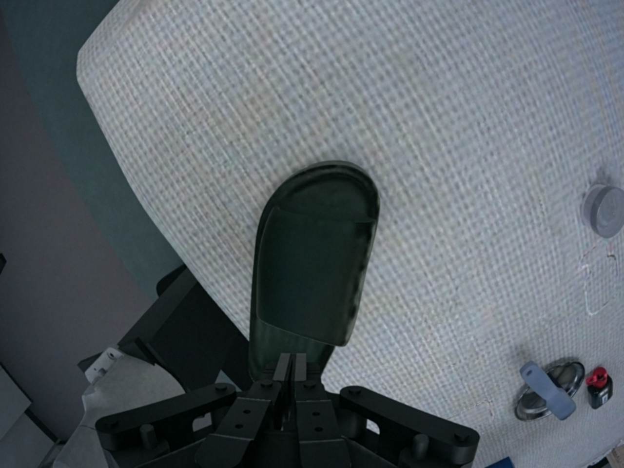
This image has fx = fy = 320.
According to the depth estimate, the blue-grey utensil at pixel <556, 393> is 322 mm from the camera.
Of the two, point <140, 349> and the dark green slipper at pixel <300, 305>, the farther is point <140, 349>.
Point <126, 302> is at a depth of 1297 mm.
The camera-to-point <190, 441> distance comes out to 92 mm.
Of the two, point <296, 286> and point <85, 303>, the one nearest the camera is point <296, 286>.
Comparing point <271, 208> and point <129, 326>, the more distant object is point <129, 326>.
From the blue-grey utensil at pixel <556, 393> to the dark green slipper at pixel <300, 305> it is 412 mm.
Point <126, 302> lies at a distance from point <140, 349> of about 1117 mm.
